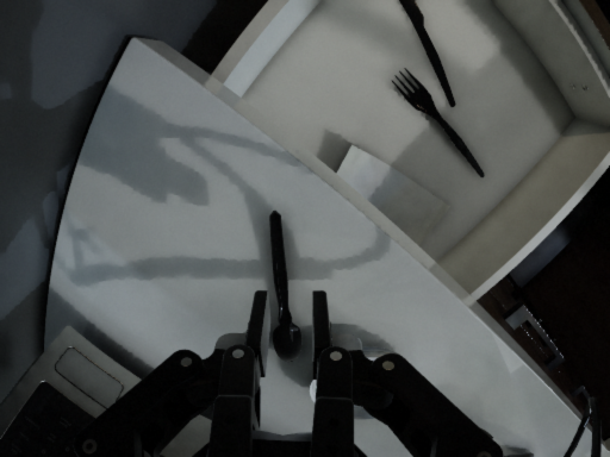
**To aim at the black spoon located at (284, 335), must I shift up or down in what my camera sees?**
Down

**The black knife located at (434, 61): left or right of the hand?**
Right

**If the end effector should aim straight at the black fork located at (428, 106), what in-plane move is needed?**
0.130 metres right and 0.086 metres up

**How much must you move, and which ways, to put your fingers on the spot at (61, 220)?**
0.204 metres left, 0.012 metres up and 0.075 metres forward

**Forward distance along the approach axis, fingertips to the black spoon located at (284, 335)?**
0.043 metres

